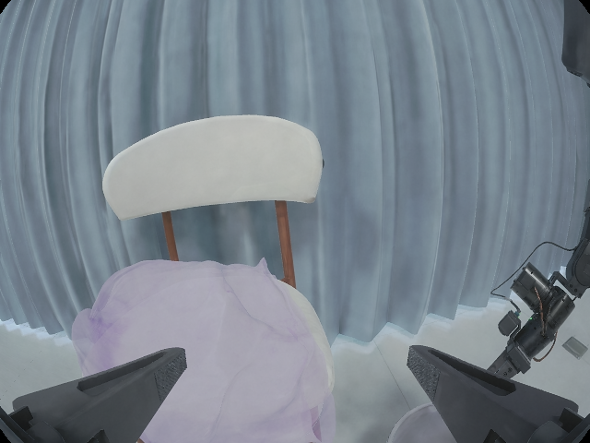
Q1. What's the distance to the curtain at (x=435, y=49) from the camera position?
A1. approx. 66.0 cm

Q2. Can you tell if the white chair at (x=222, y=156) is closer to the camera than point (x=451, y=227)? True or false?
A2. true

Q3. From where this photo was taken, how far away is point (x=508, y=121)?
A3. approx. 67.1 cm

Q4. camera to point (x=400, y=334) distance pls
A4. approx. 88.7 cm

